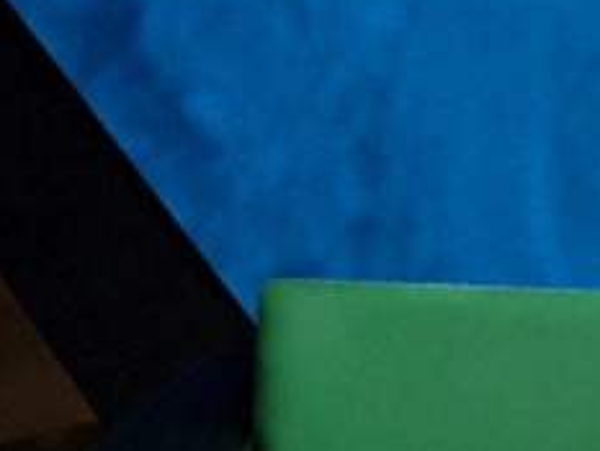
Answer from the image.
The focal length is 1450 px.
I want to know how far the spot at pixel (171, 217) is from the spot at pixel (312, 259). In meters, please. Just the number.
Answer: 0.037
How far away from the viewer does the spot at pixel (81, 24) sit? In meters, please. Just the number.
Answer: 0.336
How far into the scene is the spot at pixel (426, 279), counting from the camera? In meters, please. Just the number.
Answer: 0.307
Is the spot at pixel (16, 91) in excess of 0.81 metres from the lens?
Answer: No.
